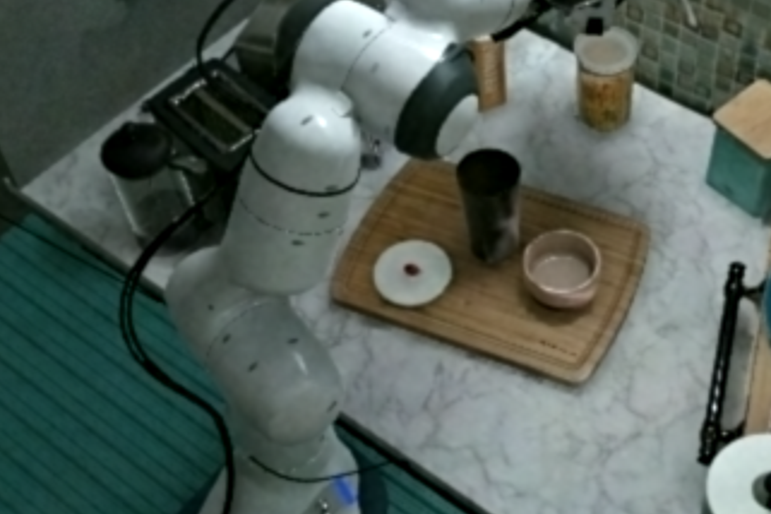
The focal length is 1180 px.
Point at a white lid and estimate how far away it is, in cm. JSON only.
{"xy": [399, 279], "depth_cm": 170.5}
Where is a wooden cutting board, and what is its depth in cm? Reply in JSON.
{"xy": [486, 315], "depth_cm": 167.5}
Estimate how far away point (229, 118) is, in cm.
171.0
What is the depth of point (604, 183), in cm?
186.1
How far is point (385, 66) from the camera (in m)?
1.106
